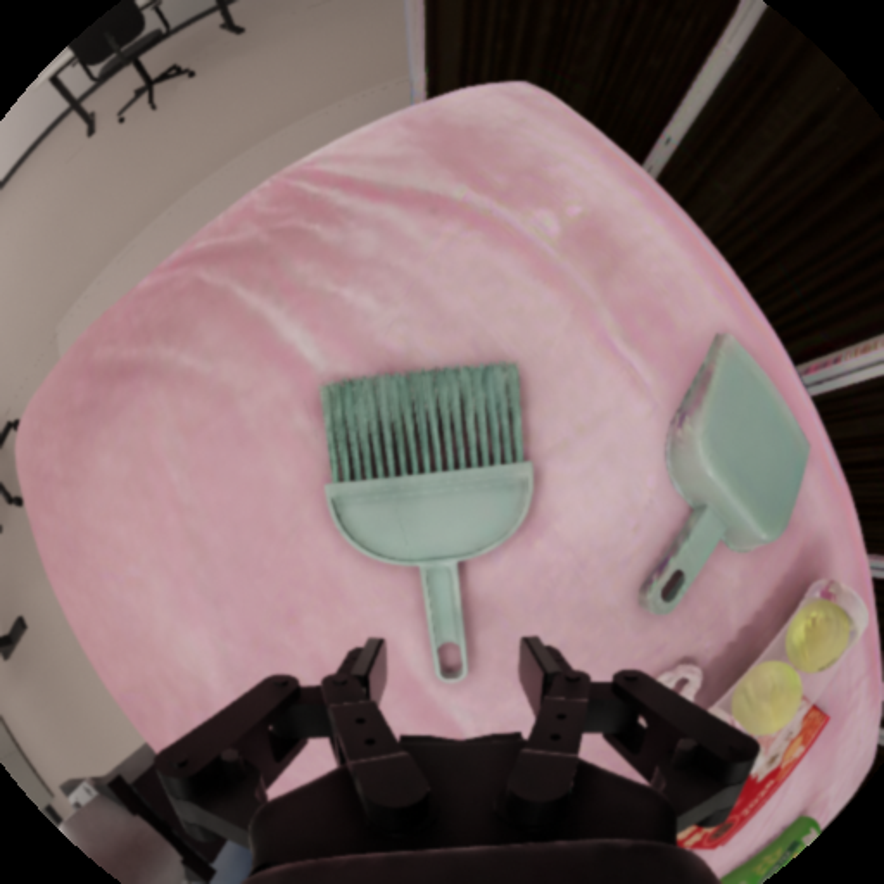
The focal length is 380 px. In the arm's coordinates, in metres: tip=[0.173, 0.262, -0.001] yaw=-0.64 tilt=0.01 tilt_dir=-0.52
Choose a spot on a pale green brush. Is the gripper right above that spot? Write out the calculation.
Pale green brush: pixel (446, 534)
Where the gripper would land: (449, 609)
Error right in the picture ≈ -0.002 m
Error up in the picture ≈ 0.046 m
Picture right, in the arm's axes = (cos(yaw), sin(yaw)) = (cos(-0.64), sin(-0.64)) = (0.802, -0.597)
Picture up, in the arm's axes = (-sin(yaw), cos(yaw)) = (0.597, 0.802)
Move = error right * picture right + error up * picture up = -0.002 * (0.802, -0.597) + 0.046 * (0.597, 0.802) = (0.026, 0.038) m
Goal = tip + move = (0.173, 0.262) + (0.026, 0.038) = (0.199, 0.300) m
Length of the move = sqrt(0.026^2 + 0.038^2) = 0.046 m
Lined up (within 0.02 m)? 0.046 >= 0.02, so no
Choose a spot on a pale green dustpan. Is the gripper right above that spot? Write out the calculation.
Pale green dustpan: pixel (734, 468)
Where the gripper would land: (449, 609)
Error right in the picture ≈ 0.192 m
Error up in the picture ≈ 0.081 m
Picture right, in the arm's axes = (cos(yaw), sin(yaw)) = (cos(-0.64), sin(-0.64)) = (0.802, -0.597)
Picture up, in the arm's axes = (-sin(yaw), cos(yaw)) = (0.597, 0.802)
Move = error right * picture right + error up * picture up = 0.192 * (0.802, -0.597) + 0.081 * (0.597, 0.802) = (0.202, -0.050) m
Goal = tip + move = (0.173, 0.262) + (0.202, -0.050) = (0.375, 0.212) m
Length of the move = sqrt(0.202^2 + (-0.050)^2) = 0.208 m
Lined up (within 0.02 m)? 0.208 >= 0.02, so no
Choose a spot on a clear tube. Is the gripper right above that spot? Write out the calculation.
Clear tube: pixel (789, 663)
Where the gripper would land: (449, 609)
Error right in the picture ≈ 0.257 m
Error up in the picture ≈ -0.072 m
Picture right, in the arm's axes = (cos(yaw), sin(yaw)) = (cos(-0.64), sin(-0.64)) = (0.802, -0.597)
Picture up, in the arm's axes = (-sin(yaw), cos(yaw)) = (0.597, 0.802)
Move = error right * picture right + error up * picture up = 0.257 * (0.802, -0.597) + (-0.072) * (0.597, 0.802) = (0.163, -0.211) m
Goal = tip + move = (0.173, 0.262) + (0.163, -0.211) = (0.336, 0.051) m
Length of the move = sqrt(0.163^2 + (-0.211)^2) = 0.267 m
Lined up (within 0.02 m)? 0.267 >= 0.02, so no
